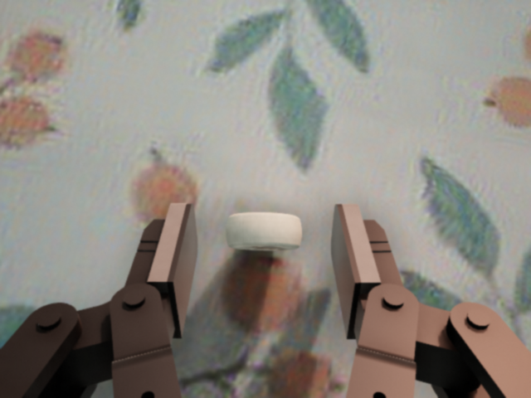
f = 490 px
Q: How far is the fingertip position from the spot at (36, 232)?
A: 8.1 centimetres
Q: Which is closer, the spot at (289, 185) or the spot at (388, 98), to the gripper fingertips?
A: The spot at (289, 185)
